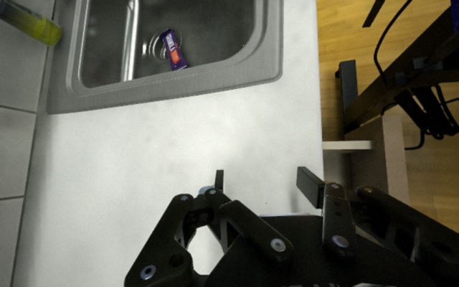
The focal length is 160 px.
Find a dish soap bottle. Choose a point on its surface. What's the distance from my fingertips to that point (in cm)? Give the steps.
Where the fingertips would meet: pixel (259, 174), depth ~ 16.8 cm
Dish soap bottle: pixel (11, 12), depth ~ 33.9 cm
Forward = object depth - fingertip depth = 33.9 - 16.8 = 17.1 cm
Right of the fingertips ~ -48.0 cm
Down from the fingertips ~ -30.2 cm
Straight-line distance = sqrt(forward**2 + right**2 + down**2) = sqrt(17.1**2 + (-48.0)**2 + (-30.2)**2) = 59.2 cm
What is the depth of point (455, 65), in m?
0.210
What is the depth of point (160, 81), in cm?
28.2
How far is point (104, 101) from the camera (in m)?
0.323
